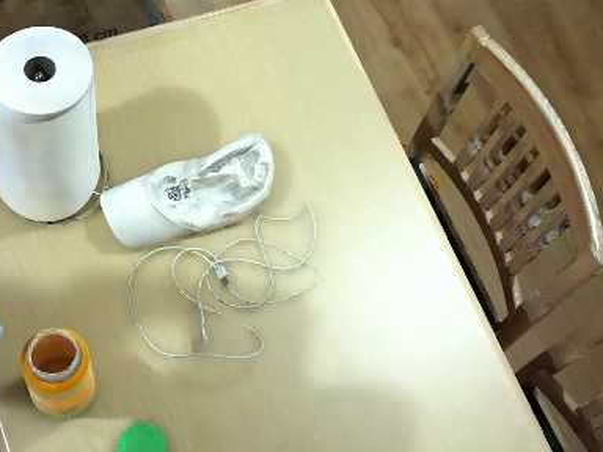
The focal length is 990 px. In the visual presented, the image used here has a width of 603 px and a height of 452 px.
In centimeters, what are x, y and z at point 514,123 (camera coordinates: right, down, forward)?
(37.0, -17.9, 170.9)

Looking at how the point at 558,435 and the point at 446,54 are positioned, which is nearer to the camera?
the point at 558,435

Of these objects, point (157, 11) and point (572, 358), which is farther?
point (157, 11)

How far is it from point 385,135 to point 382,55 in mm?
1036

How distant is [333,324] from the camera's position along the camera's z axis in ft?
5.030

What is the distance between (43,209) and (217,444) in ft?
1.433

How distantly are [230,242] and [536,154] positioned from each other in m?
0.551

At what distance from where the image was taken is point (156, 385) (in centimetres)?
145.6

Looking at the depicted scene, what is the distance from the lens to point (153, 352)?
1475 millimetres

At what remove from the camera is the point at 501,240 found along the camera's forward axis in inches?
73.47

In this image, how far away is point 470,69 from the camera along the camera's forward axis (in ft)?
5.640

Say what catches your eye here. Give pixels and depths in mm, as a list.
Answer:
- white paper towel roll (46,146): 1332 mm
- white cap (195,201): 1536 mm
- white charging cable (223,272): 1524 mm
- orange jar (57,364): 1445 mm

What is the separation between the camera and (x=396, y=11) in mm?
2731

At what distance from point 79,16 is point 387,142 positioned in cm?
58.4

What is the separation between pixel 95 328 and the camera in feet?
4.842

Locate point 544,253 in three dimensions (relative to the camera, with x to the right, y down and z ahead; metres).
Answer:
(0.618, 0.070, 2.500)

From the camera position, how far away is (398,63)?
2664 millimetres

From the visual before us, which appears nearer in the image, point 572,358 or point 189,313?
point 189,313
